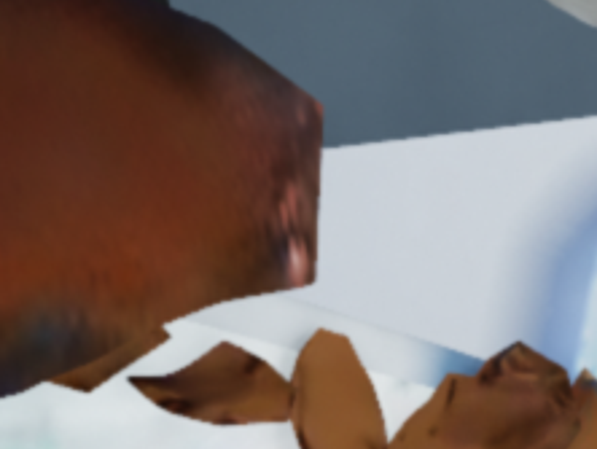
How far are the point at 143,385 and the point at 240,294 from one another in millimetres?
266

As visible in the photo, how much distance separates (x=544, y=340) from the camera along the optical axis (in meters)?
0.88

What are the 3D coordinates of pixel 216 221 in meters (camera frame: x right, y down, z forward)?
(-0.016, 0.000, 0.197)

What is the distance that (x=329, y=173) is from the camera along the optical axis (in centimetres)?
121.0

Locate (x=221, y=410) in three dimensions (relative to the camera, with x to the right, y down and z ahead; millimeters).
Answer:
(-35, 86, 443)

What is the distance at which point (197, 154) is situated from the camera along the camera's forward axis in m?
0.20

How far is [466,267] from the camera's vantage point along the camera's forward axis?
983mm

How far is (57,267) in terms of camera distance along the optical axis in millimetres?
172

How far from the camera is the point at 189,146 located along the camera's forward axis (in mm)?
199

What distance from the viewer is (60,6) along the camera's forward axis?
195 millimetres

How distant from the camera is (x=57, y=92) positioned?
18.8 centimetres

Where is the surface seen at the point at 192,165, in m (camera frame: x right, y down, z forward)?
(-0.021, -0.011, 0.197)

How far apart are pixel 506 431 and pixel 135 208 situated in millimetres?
462

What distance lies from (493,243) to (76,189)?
2.693ft

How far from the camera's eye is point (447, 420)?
23.70 inches
